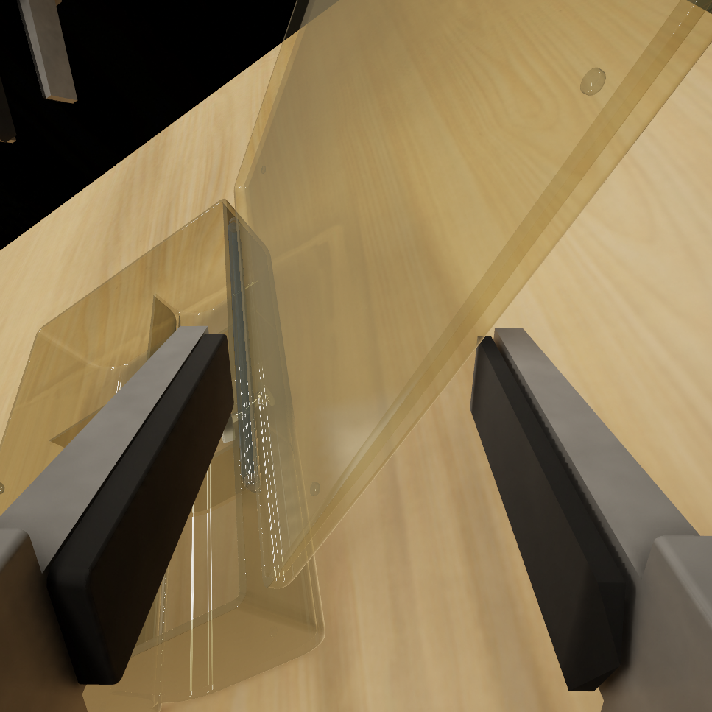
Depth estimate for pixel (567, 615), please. 44 mm
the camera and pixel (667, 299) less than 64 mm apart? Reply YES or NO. NO
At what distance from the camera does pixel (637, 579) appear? 39 mm
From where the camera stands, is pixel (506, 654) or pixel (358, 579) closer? pixel (506, 654)
